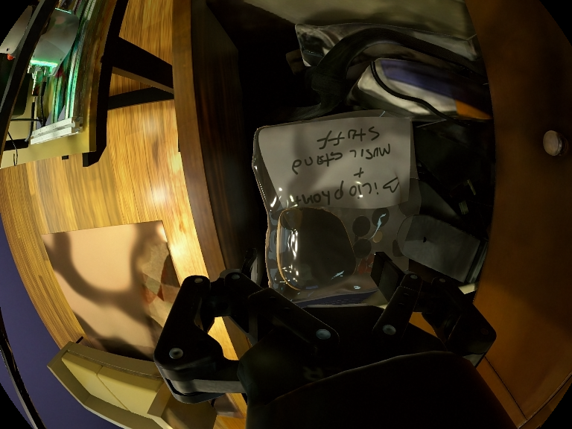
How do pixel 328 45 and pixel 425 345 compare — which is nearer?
pixel 425 345

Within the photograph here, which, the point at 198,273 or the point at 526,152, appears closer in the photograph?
the point at 526,152

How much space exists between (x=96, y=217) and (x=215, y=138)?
1640 mm

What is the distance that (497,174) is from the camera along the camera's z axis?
11.8 cm

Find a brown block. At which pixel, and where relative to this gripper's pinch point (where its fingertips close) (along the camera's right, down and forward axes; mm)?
(297, 59), offset (-10, -195, 31)

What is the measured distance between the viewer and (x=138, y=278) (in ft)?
4.24

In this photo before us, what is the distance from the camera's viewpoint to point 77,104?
1.060 ft

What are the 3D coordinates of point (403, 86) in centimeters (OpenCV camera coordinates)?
(8.7, -9.5, 13.6)

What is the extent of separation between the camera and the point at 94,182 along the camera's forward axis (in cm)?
113.2

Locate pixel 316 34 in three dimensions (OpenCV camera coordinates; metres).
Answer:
(0.028, -0.167, 0.165)

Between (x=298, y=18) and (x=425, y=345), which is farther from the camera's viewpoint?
(x=298, y=18)

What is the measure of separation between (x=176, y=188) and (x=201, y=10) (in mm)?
1129

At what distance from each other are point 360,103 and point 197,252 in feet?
3.99

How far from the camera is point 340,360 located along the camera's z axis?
66mm

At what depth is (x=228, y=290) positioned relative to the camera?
108 millimetres

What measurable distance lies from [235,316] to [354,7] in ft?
0.89

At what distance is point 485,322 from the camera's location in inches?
2.72

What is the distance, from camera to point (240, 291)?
0.10m

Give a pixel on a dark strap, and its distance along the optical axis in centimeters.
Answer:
(333, 62), 13.0 centimeters
